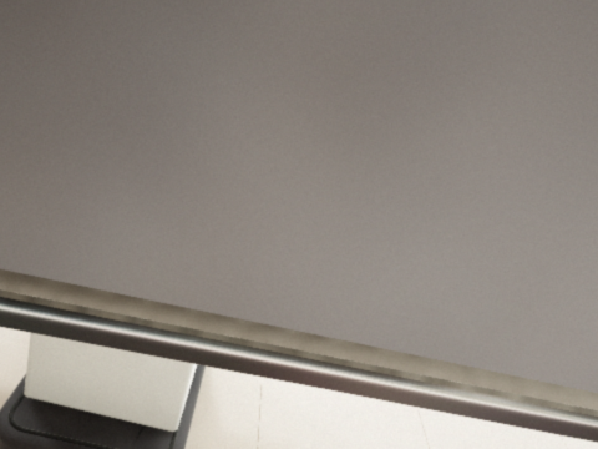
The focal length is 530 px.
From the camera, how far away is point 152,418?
1.425 m

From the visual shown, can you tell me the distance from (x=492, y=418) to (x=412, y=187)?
29.5cm

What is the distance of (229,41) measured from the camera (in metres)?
0.409

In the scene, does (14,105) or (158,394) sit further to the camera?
(158,394)

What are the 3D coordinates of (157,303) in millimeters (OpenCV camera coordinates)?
(-131, 73, 495)

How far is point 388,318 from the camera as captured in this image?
512mm

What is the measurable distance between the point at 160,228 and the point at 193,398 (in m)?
1.235

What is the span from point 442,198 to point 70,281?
0.342 metres

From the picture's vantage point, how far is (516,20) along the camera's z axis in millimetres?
409

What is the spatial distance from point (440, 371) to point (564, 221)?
18.8cm

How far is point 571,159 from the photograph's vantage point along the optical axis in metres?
0.454

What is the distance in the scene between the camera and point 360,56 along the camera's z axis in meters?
0.416

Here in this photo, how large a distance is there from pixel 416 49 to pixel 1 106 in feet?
1.080

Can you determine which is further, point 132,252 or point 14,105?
point 132,252

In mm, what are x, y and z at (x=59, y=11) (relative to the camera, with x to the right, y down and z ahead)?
(-178, -158, 397)

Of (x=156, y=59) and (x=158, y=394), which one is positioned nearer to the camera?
(x=156, y=59)

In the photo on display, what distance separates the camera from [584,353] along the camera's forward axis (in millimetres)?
535

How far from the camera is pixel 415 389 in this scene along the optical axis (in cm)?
56.1

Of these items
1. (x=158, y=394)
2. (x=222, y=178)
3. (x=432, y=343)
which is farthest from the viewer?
(x=158, y=394)

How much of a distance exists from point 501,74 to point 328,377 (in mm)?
332

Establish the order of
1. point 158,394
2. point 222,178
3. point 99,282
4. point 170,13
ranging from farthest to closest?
point 158,394, point 99,282, point 222,178, point 170,13

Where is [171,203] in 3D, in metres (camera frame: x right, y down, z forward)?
(-0.110, -0.018, 0.459)

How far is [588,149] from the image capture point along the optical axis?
1.481 feet
